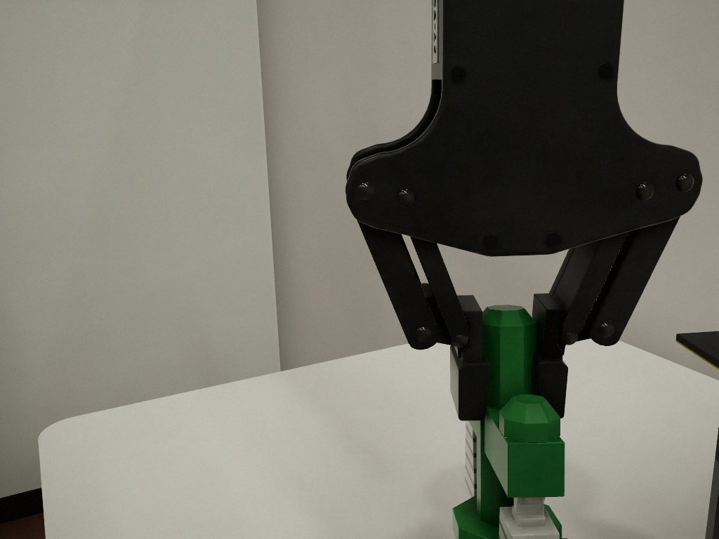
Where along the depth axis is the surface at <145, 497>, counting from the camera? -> About 0.496m.
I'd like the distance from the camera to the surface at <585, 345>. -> About 0.753m.
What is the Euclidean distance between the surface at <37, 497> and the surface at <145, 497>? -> About 1.442m.
